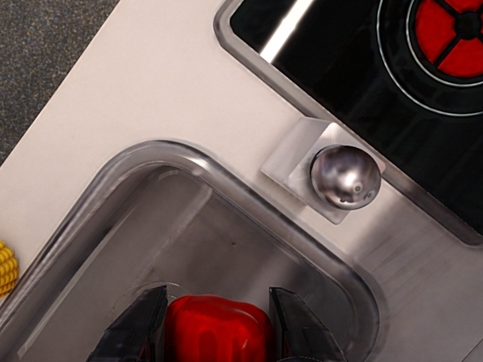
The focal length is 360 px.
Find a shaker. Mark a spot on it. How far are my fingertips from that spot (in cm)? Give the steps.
Where the fingertips would meet: pixel (218, 318), depth ≈ 14.4 cm
Shaker: pixel (326, 186), depth ≈ 12.5 cm
Ahead = object depth - fingertip depth = 12.5 - 14.4 = -1.9 cm
Right of the fingertips ≈ 3.8 cm
Down from the fingertips ≈ -5.4 cm
Total distance = √(ahead² + right² + down²) = √((-1.9)² + 3.8² + (-5.4)²) = 6.9 cm
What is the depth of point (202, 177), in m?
0.203
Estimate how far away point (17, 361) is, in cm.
28.5
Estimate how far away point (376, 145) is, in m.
0.203
